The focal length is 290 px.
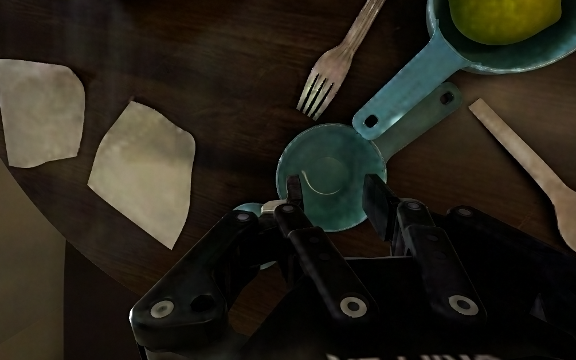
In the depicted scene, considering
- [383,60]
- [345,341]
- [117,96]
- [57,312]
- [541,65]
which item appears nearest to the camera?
[345,341]

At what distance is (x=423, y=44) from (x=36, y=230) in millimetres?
1188

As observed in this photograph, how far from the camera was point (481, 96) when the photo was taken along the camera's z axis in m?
0.220

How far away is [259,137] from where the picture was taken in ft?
0.879

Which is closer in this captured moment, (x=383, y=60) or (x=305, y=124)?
(x=383, y=60)

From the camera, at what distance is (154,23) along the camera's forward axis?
0.887 feet

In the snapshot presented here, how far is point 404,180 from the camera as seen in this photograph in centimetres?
24.5

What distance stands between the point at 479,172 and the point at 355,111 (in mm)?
107

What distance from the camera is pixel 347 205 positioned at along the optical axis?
0.246 meters

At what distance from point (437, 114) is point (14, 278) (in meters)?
1.251

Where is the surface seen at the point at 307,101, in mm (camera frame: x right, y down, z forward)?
(16, -65, 245)

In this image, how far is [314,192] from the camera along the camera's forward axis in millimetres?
254

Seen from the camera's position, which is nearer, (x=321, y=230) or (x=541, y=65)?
(x=321, y=230)

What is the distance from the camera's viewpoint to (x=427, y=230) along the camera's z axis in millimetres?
99

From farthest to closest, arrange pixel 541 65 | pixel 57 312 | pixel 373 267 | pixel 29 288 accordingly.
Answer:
pixel 57 312, pixel 29 288, pixel 541 65, pixel 373 267

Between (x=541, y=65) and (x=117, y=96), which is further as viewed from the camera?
(x=117, y=96)

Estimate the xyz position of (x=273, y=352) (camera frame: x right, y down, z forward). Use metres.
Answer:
(-0.003, 0.039, 0.065)

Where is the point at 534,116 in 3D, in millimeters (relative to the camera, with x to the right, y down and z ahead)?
(180, -46, 215)

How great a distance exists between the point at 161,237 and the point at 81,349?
803 mm

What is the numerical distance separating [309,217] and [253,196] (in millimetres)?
69

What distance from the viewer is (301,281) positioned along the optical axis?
8.8 cm

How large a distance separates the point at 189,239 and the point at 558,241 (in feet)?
1.057

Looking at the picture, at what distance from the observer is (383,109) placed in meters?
0.191
